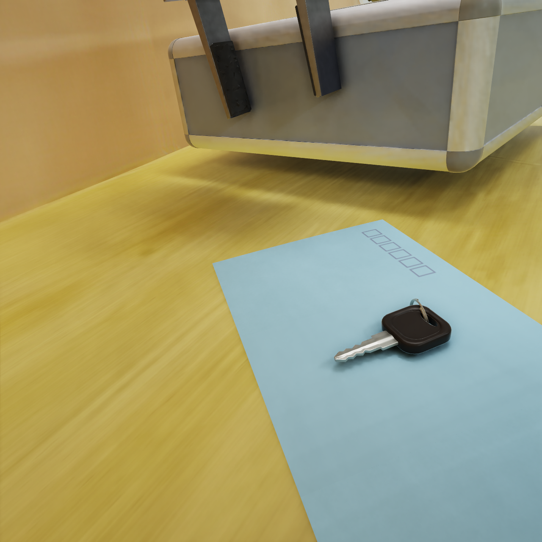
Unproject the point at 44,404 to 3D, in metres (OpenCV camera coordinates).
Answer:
(-0.087, 0.051, 0.157)

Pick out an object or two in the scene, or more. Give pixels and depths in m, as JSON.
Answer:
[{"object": "black headed key", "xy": [423, 330], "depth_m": 0.152}]

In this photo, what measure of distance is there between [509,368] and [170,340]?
0.132 meters

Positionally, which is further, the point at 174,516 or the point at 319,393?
the point at 319,393

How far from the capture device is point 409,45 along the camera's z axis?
23.5 cm

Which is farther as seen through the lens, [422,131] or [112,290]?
[422,131]

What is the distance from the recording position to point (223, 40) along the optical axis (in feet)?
1.017

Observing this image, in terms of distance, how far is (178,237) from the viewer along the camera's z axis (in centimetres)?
27.6

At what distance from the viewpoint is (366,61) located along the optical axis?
0.840ft

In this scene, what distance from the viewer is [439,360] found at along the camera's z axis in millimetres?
146

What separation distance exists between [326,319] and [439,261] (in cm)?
7.2

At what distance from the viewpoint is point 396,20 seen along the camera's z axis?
234mm

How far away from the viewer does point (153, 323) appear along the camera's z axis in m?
0.193

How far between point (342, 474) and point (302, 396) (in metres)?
0.031

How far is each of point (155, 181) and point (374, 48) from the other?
23.9cm

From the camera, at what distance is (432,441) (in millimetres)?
119

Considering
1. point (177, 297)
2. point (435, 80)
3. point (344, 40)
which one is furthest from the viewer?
point (344, 40)

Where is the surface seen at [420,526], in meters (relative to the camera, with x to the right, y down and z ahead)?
(0.037, 0.062, 0.100)
